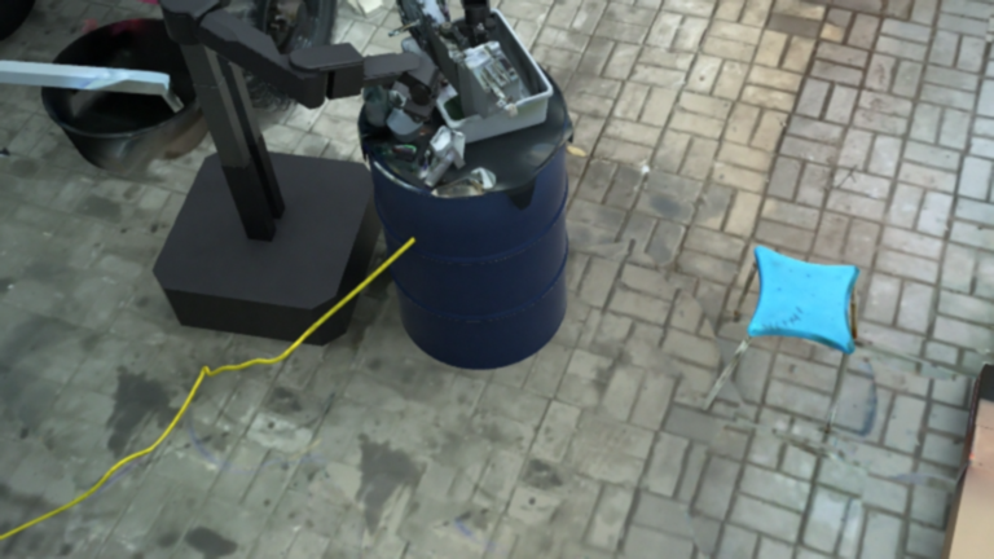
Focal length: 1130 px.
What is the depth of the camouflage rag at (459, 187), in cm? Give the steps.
True size ~ 12.2 cm
Edge pixels: (434, 189), (482, 186)
Size in pixels = sqrt((482 - 434)**2 + (189 - 186)**2) = 48 px
Depth = focal length * true size / size in pixels = 1130 * 12.2 / 48 = 287.2 cm
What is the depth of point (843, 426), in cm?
339.1
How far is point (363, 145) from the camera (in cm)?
302.7
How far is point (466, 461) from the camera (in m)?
3.388
